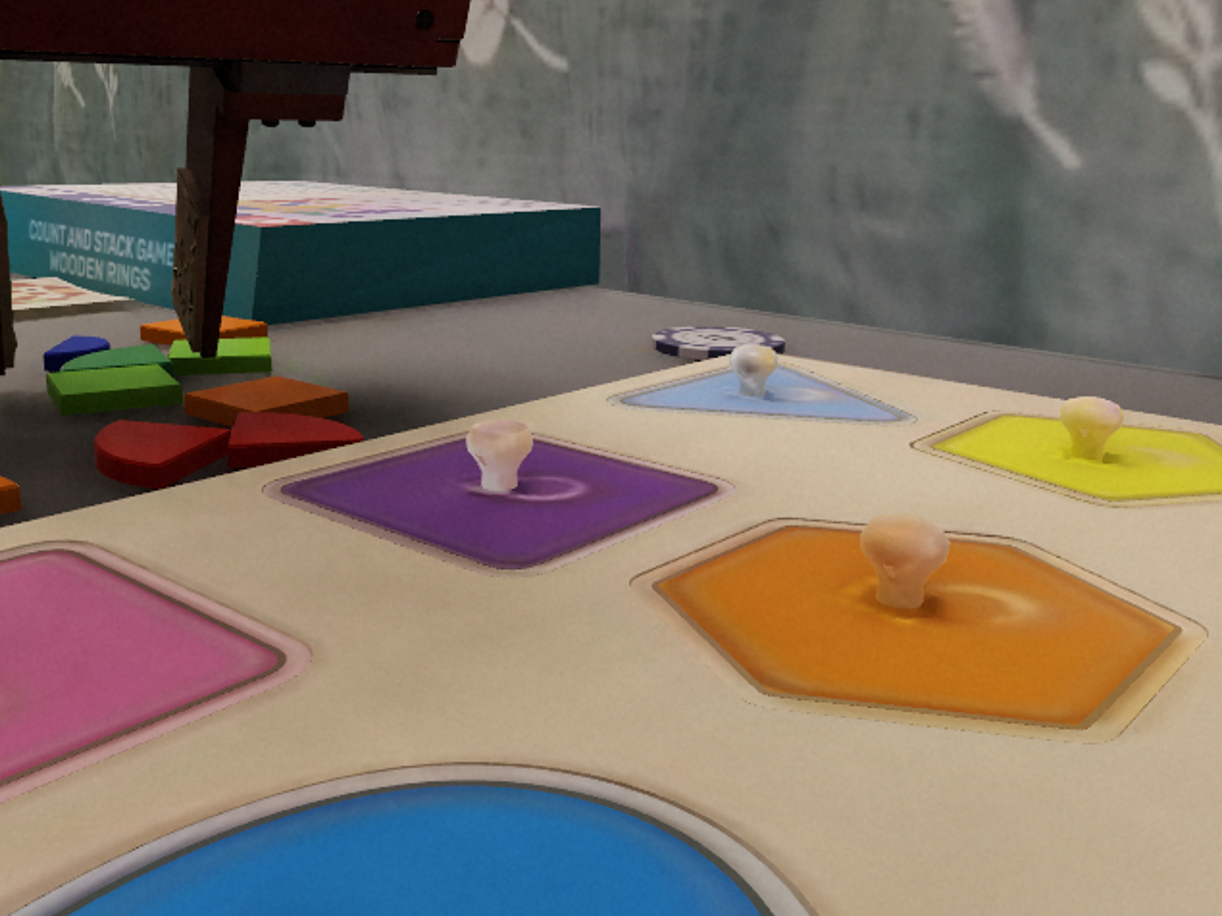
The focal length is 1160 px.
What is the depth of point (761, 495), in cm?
19.5
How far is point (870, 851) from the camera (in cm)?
10.0
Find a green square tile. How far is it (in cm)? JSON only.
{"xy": [66, 393], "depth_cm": 25.9}
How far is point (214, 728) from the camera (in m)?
0.117
